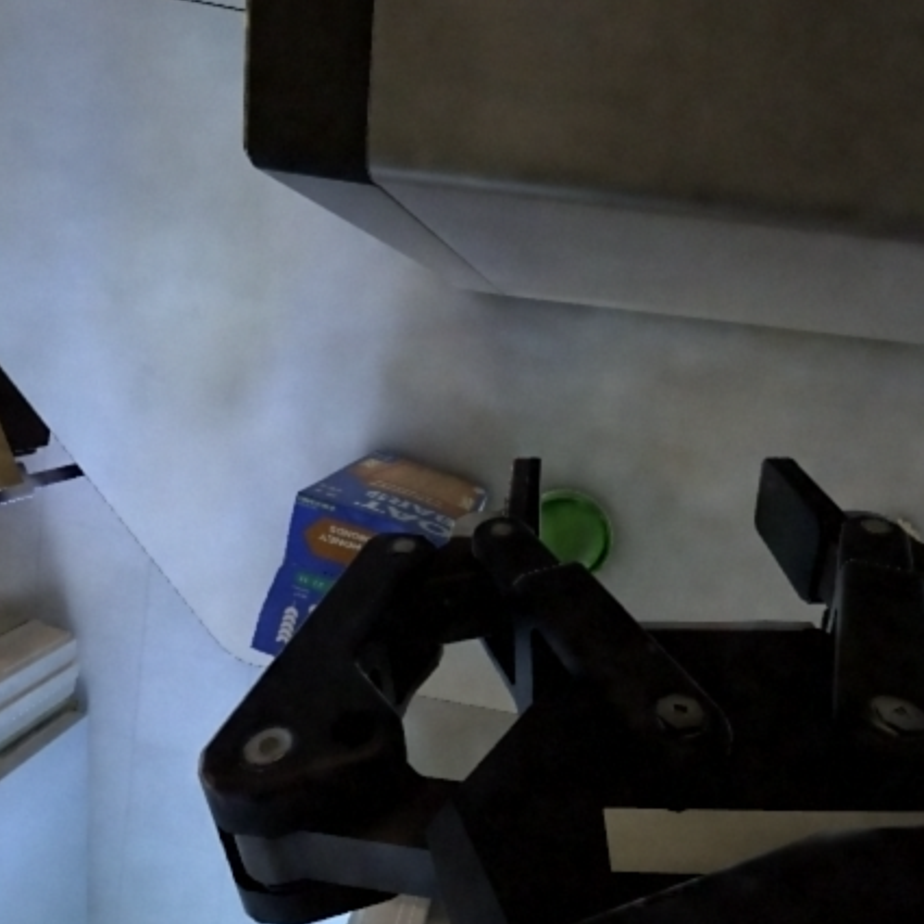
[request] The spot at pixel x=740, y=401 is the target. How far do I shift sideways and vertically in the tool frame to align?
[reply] right by 10.9 cm, down by 5.8 cm
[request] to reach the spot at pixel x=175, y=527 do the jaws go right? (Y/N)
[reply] N
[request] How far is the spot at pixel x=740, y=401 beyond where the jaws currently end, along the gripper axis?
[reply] about 26.1 cm
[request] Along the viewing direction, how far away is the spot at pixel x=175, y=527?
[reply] about 47.0 cm
